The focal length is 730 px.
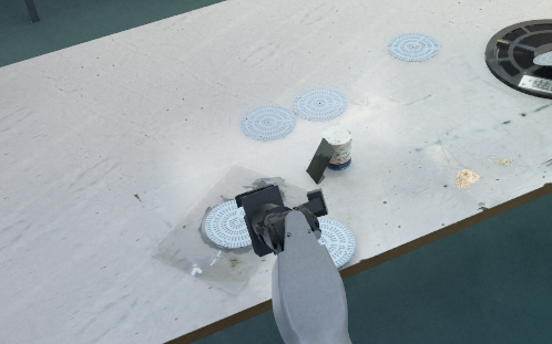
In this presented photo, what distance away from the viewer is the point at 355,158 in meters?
1.540

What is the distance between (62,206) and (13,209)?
10.3 centimetres

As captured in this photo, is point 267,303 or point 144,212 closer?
point 267,303

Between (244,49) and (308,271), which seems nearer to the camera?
(308,271)

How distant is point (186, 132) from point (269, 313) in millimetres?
813

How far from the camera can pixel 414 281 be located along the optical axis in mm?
2291

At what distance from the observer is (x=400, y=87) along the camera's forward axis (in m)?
1.709

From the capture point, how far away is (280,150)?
62.14 inches

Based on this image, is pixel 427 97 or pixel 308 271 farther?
pixel 427 97

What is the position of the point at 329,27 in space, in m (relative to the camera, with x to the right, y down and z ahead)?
(0.142, -0.383, 1.931)

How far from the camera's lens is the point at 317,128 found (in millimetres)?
1624

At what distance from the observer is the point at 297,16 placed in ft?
6.517

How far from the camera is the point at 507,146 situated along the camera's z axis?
152.9cm

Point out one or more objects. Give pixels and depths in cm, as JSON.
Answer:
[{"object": "grey paste scraper", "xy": [317, 173], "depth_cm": 148.7}, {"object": "solder paste jar", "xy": [343, 142], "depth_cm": 146.6}, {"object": "round board", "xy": [333, 107], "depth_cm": 167.1}]

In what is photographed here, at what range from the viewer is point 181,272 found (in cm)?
134.8

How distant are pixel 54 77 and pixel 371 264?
98.6 centimetres

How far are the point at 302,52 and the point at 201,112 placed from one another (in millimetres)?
327

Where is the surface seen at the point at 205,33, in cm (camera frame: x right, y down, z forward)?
(-18.8, -37.1, 195.8)
